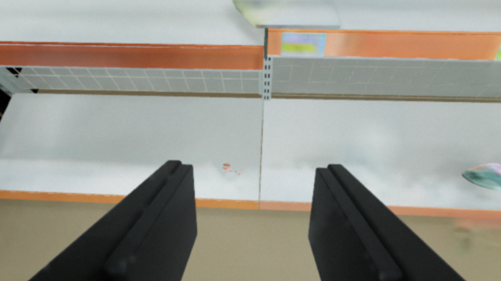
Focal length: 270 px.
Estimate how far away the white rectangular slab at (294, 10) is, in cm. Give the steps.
True span ~ 12.3 cm
Edges: (237, 10), (334, 10)
Span in the image = 334 - 237 = 97 px
Depth = focal length * true span / span in the image = 270 * 12.3 / 97 = 34.2 cm
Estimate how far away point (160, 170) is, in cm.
6.5
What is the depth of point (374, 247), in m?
0.040
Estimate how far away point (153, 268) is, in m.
0.045
